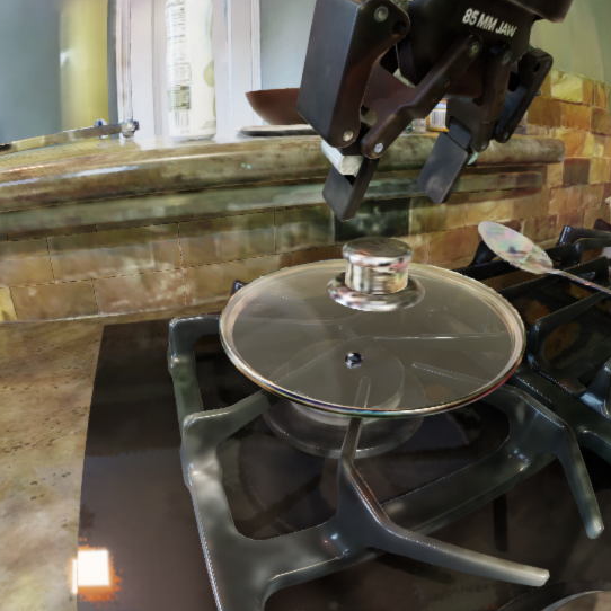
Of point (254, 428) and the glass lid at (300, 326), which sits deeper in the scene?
Between point (254, 428) and the glass lid at (300, 326), the more distant from the lens is point (254, 428).
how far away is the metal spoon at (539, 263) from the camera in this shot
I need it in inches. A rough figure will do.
The metal spoon at (539, 263) appears at a camera distance of 13 in.
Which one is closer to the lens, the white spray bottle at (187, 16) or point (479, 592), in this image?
From the camera's viewpoint, the closer of the white spray bottle at (187, 16) and point (479, 592) is point (479, 592).
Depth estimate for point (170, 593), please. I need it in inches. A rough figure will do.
The depth of point (170, 593) is 6 in.
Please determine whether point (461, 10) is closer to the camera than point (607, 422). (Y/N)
Y
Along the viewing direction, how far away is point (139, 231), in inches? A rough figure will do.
From the look of it, point (139, 231) is 15 in from the camera.
